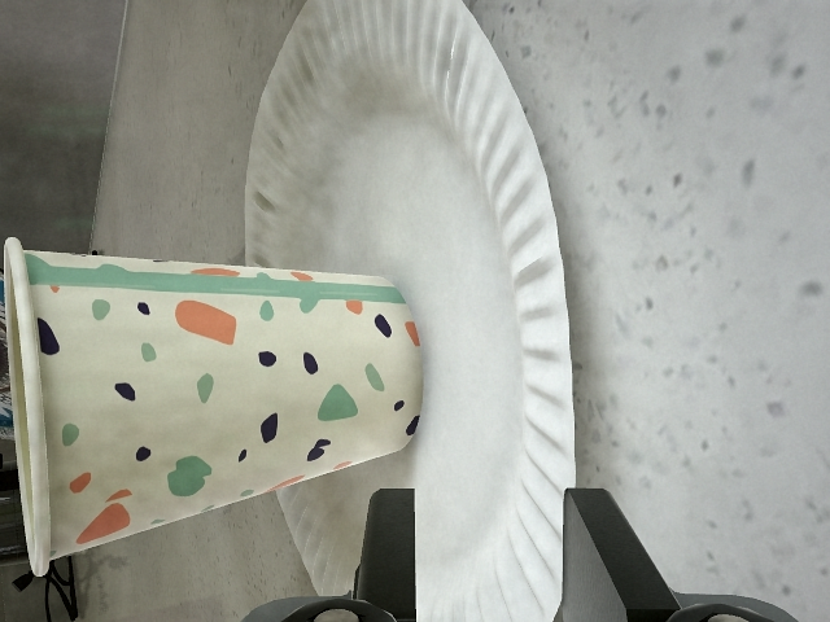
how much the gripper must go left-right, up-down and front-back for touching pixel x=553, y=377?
18mm right, 16mm up, 49mm forward
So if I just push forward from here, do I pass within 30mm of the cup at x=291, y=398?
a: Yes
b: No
b
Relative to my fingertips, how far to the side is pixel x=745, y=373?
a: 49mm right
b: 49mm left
a
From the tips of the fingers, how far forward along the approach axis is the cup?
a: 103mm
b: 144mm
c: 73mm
a
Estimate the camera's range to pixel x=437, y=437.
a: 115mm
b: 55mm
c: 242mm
c
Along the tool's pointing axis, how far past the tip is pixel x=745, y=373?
30mm
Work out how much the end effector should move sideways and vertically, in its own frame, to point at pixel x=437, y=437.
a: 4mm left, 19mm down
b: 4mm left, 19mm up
a
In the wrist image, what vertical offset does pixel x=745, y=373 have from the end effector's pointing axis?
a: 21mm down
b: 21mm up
b
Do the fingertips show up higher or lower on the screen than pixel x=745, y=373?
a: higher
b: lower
b
